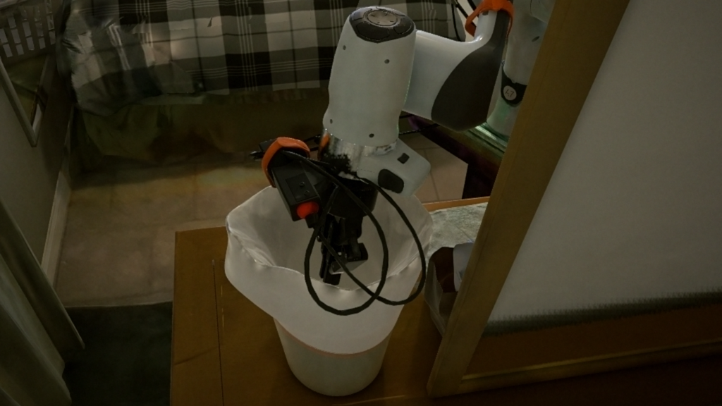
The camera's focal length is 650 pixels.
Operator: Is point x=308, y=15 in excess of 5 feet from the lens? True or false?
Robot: true
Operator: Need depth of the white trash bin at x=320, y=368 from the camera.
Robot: 3.0 feet
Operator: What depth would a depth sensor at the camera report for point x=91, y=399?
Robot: 6.2 feet
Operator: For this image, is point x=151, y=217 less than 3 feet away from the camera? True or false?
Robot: false
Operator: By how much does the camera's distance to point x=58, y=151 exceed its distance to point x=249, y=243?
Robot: 5.3 feet
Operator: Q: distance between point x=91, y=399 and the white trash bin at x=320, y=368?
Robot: 4.2 feet
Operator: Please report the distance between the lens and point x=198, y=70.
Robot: 7.0 feet
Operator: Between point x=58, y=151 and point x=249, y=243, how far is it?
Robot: 6.3 feet
